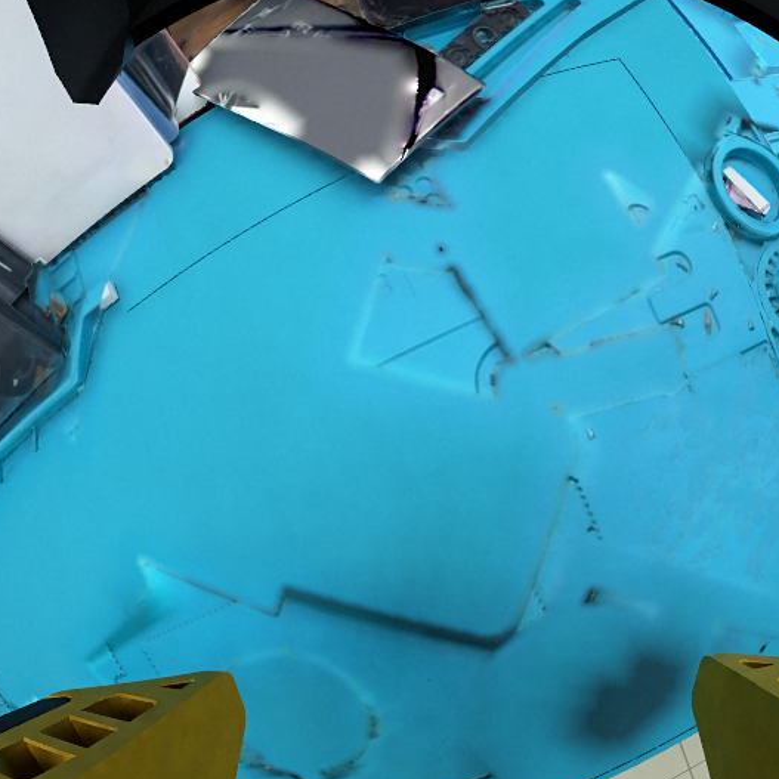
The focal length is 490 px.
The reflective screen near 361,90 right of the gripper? No.
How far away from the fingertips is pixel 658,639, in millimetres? 105 millimetres.
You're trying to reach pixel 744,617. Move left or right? Right.
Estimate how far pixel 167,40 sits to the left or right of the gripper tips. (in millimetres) Left: 99 millimetres.
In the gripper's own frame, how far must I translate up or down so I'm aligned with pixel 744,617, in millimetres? Down: 37 millimetres.
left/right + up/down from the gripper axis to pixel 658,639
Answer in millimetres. Right: 72 millimetres, down: 41 millimetres.
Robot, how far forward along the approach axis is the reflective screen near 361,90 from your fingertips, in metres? 0.084 metres.
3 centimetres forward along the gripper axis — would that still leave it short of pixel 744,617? Yes.
